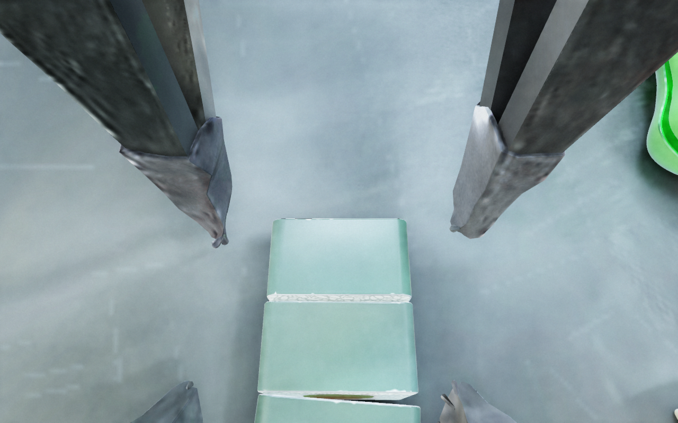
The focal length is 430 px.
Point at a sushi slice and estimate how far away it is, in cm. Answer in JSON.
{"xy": [347, 356], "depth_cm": 10.1}
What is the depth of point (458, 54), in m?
0.19
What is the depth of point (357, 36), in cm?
19.8
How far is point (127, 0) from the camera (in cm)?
6.6
